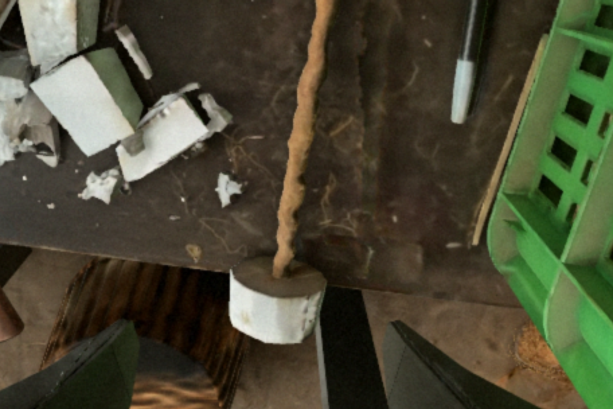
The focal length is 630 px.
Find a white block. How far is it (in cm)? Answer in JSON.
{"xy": [89, 78], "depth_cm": 35.2}
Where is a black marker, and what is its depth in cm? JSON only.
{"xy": [473, 31], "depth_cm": 36.2}
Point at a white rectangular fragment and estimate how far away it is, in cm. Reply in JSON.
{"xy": [163, 131], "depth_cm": 37.6}
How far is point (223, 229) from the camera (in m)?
0.423
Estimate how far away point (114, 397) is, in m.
0.130
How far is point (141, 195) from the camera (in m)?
0.413
